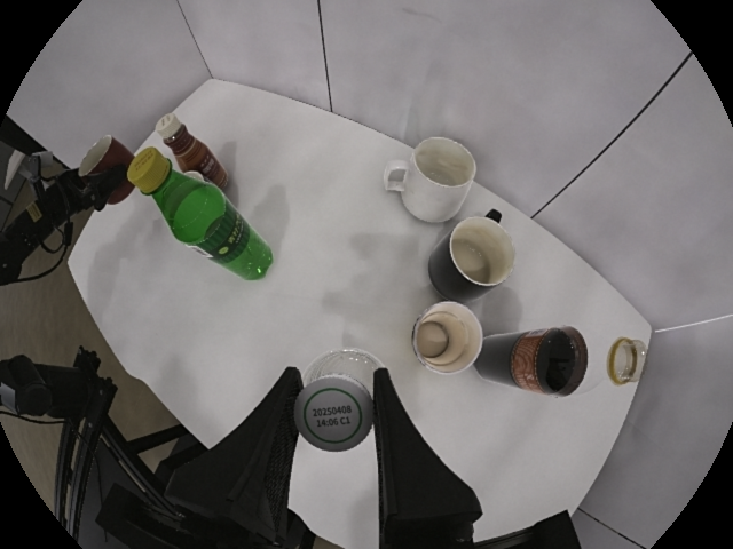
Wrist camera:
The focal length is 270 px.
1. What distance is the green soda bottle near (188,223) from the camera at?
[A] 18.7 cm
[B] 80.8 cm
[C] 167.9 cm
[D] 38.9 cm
A
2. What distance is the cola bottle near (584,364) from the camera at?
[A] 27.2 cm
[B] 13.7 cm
B
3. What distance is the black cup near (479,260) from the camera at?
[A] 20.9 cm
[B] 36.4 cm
B
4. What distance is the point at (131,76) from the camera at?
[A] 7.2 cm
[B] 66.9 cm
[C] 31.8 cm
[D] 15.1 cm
C
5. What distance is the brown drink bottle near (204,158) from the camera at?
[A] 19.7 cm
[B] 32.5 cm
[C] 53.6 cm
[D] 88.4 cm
B
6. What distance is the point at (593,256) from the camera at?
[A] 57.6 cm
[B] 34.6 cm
B
